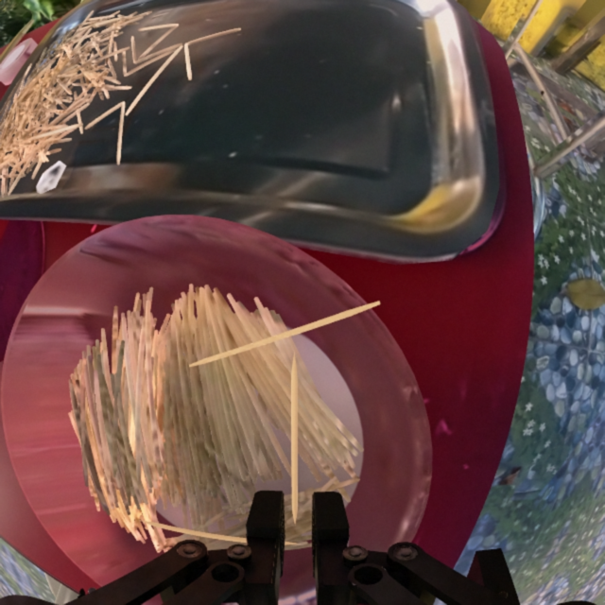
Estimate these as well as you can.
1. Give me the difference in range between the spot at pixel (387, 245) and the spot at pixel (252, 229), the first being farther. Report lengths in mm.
Roughly 22 millimetres.
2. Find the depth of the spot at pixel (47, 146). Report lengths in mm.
Roughly 105 millimetres.
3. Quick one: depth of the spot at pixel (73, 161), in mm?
Roughly 110 millimetres.
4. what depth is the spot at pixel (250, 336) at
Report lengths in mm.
Roughly 96 millimetres.
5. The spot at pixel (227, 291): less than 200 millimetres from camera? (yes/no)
Yes.
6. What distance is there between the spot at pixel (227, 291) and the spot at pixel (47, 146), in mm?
Roughly 133 millimetres.
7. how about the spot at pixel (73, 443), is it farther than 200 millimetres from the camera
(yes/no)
No.
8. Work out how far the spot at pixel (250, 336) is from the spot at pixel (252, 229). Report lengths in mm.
Roughly 37 millimetres.
